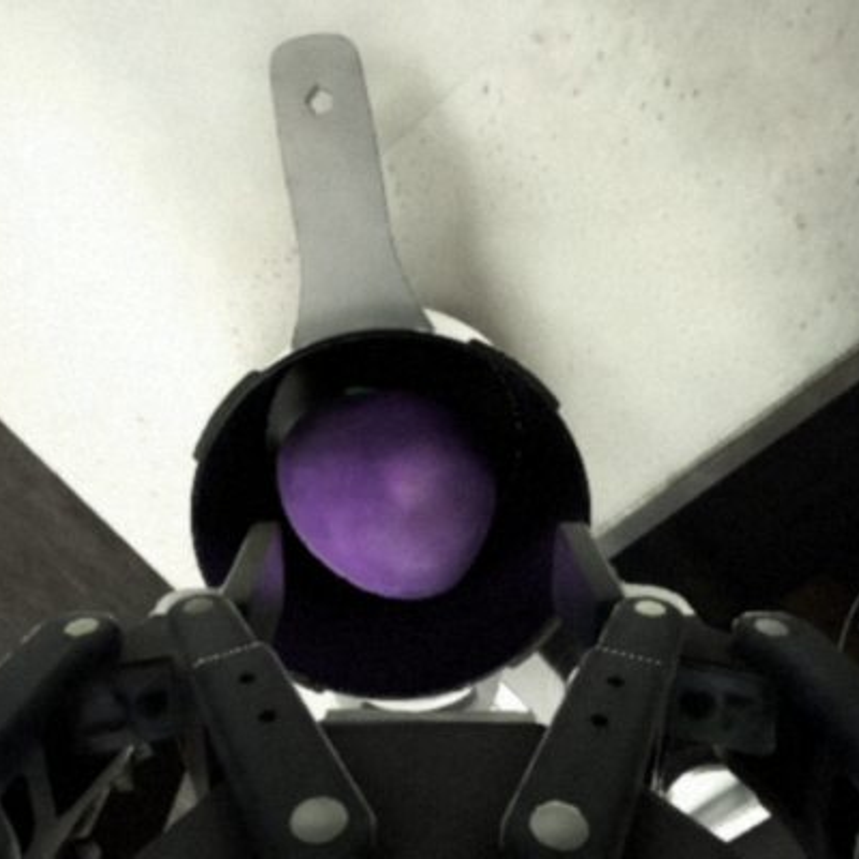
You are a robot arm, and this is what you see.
(1) How wide does the hand have to open to take the purple toy?
a: 0.67 m
b: 0.16 m
c: 0.32 m
d: 0.08 m
Solution: d: 0.08 m
(2) What distance is the purple toy from the camera at?
a: 0.45 m
b: 0.88 m
c: 0.23 m
d: 0.11 m
Solution: c: 0.23 m
